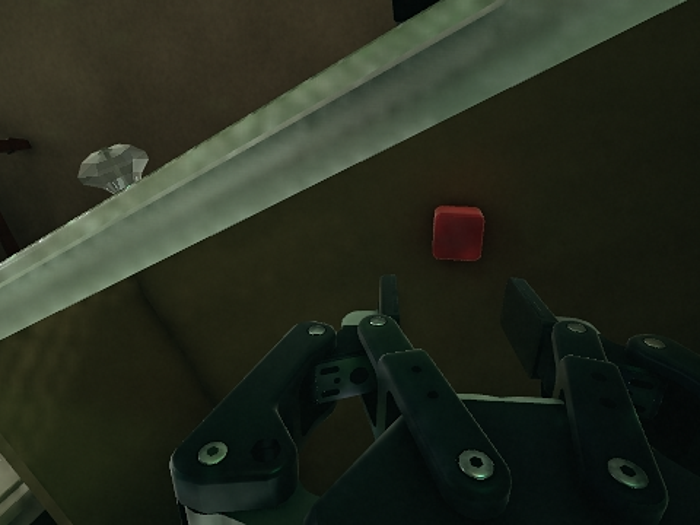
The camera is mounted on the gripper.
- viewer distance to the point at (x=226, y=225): 131mm.
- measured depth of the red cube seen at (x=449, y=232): 217mm.
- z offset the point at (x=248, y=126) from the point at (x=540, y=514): 42mm.
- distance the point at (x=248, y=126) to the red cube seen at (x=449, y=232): 136mm.
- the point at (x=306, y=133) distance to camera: 116mm.
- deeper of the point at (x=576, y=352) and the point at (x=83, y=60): The point at (x=83, y=60).
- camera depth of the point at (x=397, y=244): 252mm.
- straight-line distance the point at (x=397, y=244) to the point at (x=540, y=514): 192mm.
